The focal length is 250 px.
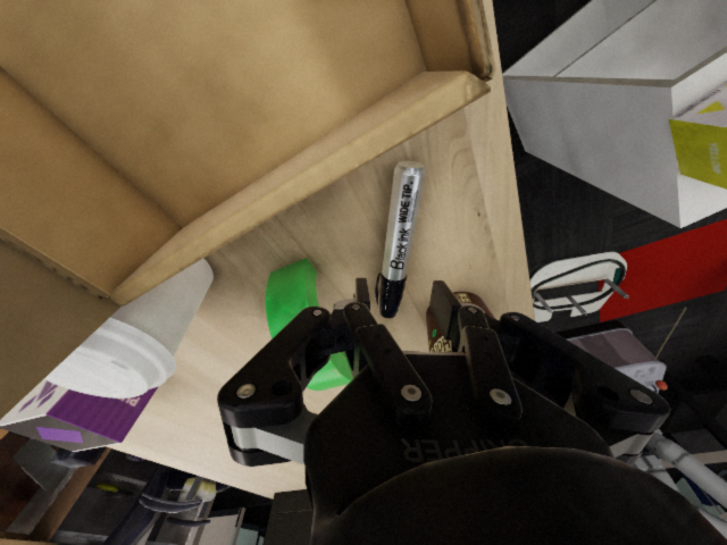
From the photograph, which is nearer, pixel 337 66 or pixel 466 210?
pixel 337 66

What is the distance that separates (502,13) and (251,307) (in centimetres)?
107.0

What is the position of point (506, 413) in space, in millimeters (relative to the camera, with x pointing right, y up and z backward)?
(38, -38, -68)

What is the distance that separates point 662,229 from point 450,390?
1.77 meters

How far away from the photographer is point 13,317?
0.11 m

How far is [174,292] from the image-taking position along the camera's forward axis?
0.607 feet

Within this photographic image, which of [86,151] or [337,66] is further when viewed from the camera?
[86,151]

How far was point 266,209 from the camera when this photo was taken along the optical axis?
11.1 cm

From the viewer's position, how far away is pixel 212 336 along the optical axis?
0.965ft

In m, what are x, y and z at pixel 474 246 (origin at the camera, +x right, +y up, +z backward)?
(0.095, 0.022, -0.217)

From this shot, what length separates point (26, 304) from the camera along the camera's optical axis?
0.381 ft

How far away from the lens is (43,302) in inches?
4.77

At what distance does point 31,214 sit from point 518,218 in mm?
299

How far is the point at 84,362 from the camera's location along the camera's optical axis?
0.15 meters

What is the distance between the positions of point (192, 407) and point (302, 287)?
0.36 metres

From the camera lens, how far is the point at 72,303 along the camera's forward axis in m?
0.13

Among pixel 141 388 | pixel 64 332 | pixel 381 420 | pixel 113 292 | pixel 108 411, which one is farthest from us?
pixel 108 411
